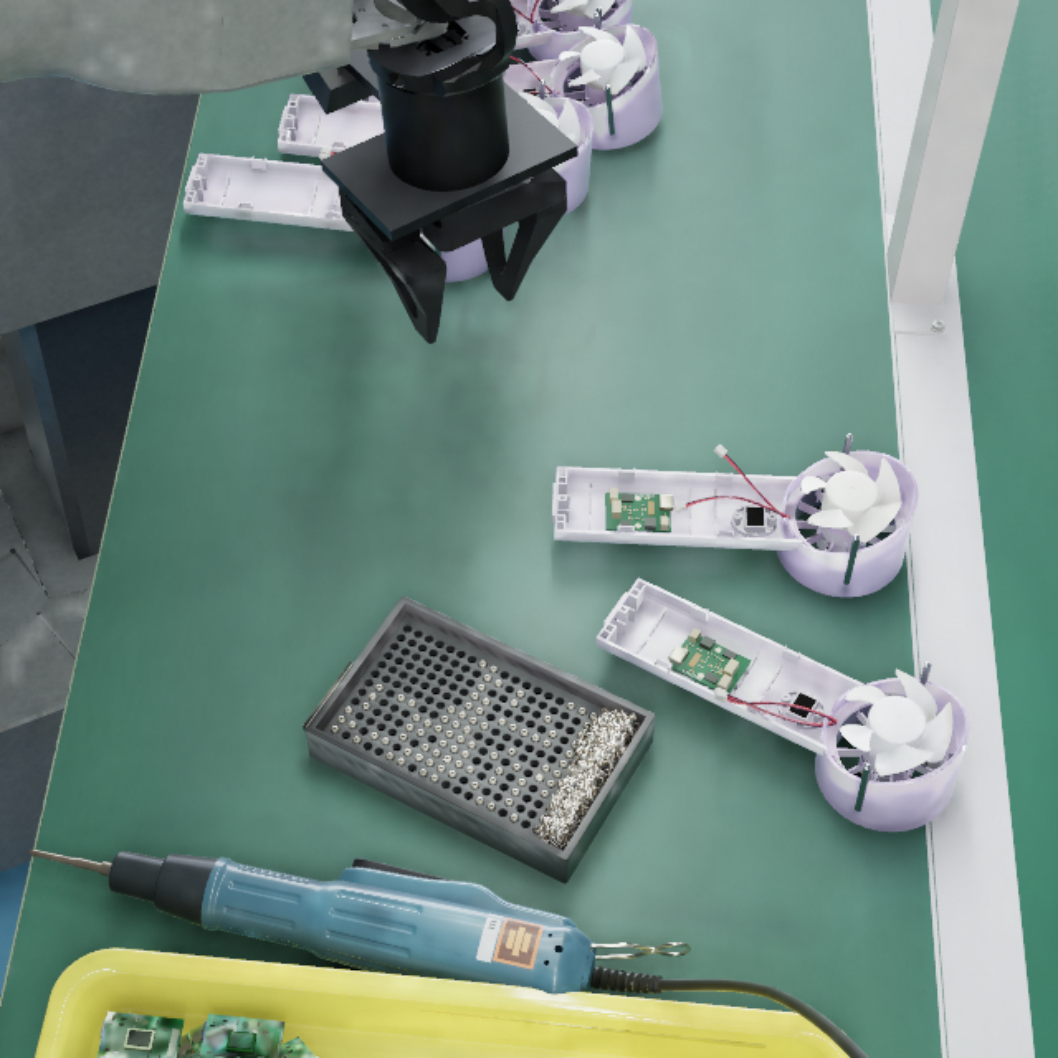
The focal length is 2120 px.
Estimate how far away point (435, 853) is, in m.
0.95
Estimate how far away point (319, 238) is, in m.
1.18
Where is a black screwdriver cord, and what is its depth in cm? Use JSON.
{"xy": [632, 979], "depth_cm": 88.0}
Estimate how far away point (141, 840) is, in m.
0.95
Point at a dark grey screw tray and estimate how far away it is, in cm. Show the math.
Position in the image: (481, 731)
Endpoints: (345, 666), (616, 802)
Size in the image = sqrt((616 - 345)**2 + (802 - 666)**2) = 303 px
Physical size ~ 14.1 cm
Distance = focal length * physical size / size in the image = 2120 * 14.1 / 303 = 98.7 cm
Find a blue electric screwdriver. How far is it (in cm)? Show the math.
Position in the image: (557, 956)
Endpoints: (345, 965), (368, 859)
Size in the image = sqrt((368 - 345)**2 + (965 - 859)**2) = 108 px
Physical size ~ 4.6 cm
Distance = focal length * physical size / size in the image = 2120 * 4.6 / 108 = 90.3 cm
